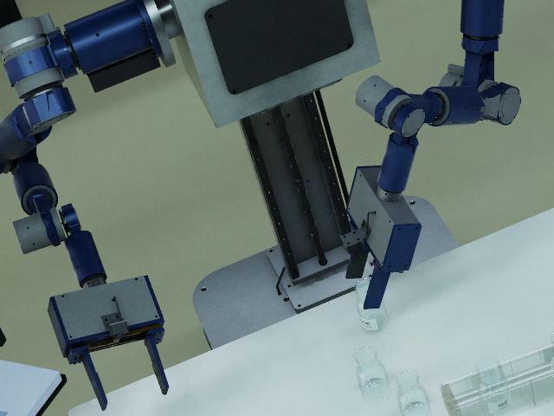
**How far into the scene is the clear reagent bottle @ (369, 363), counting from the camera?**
It's 8.2 ft away.

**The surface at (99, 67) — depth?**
Approximately 8.4 ft.

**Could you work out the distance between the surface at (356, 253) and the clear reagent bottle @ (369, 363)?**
It's about 0.6 ft.

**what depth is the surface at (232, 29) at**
It's about 8.3 ft away.

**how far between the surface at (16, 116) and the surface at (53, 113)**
~0.4 ft

